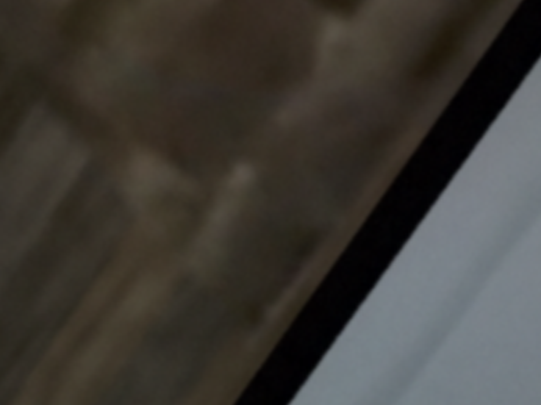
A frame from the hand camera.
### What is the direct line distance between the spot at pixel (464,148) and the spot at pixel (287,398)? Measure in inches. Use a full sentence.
The spot at pixel (287,398) lies at a distance from the spot at pixel (464,148) of about 9.2in.

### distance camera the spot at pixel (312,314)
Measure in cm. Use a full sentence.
The range from the camera to the spot at pixel (312,314) is 104.4cm.

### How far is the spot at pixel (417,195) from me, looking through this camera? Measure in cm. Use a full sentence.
The camera is separated from the spot at pixel (417,195) by 98.7cm.

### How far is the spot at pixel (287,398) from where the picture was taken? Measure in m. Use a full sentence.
The camera sees the spot at pixel (287,398) at a depth of 0.990m.

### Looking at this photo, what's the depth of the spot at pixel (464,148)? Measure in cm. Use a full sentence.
The estimated depth of the spot at pixel (464,148) from the camera is 97.5cm.

